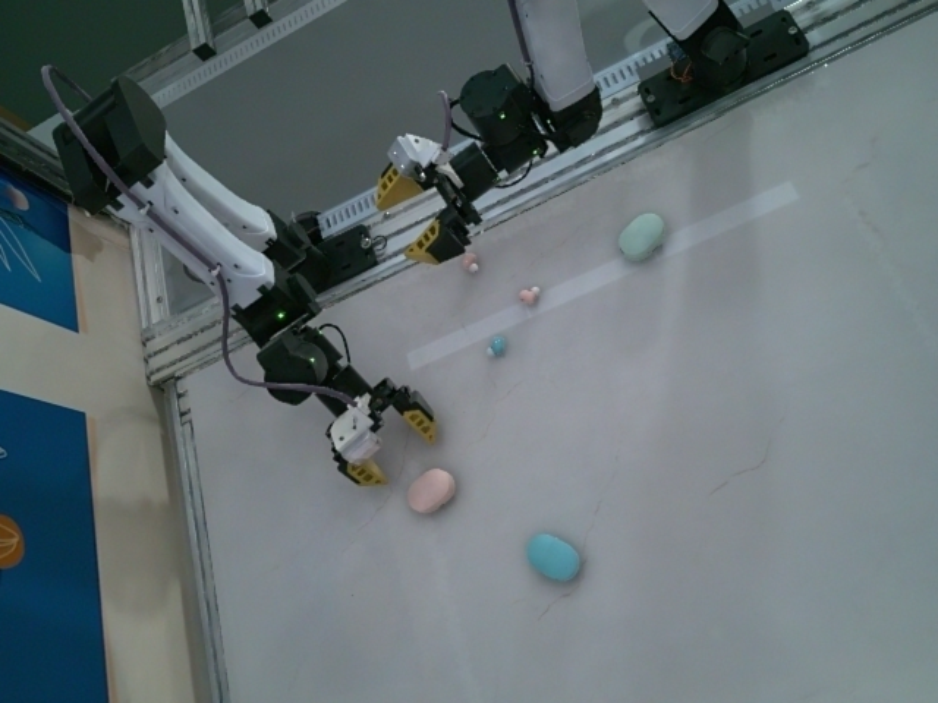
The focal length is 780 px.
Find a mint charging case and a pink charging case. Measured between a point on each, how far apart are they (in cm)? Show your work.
Mint charging case: at (650, 230), depth ≈ 92.6 cm
Pink charging case: at (424, 488), depth ≈ 93.6 cm
Gap in the image plane ≈ 41.1 cm
Depth gap = 93.6 - 92.6 = 1.0 cm
Total distance = √(gap in the image plane² + depth gap²) = √(41.1² + 1.0²) = 41.1 cm
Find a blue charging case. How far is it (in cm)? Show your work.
Pixel: (559, 564)
Edge pixels: (529, 543), (577, 572)
Apparent span = √((577 - 529)² + (572 - 543)²) = 56 px
Actual span ≈ 6.1 cm
Depth = focal length · actual span / apparent span = 780 · 6.1 / 56 = 85.0 cm
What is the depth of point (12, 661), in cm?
80.9
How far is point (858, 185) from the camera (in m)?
0.88
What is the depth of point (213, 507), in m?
1.07
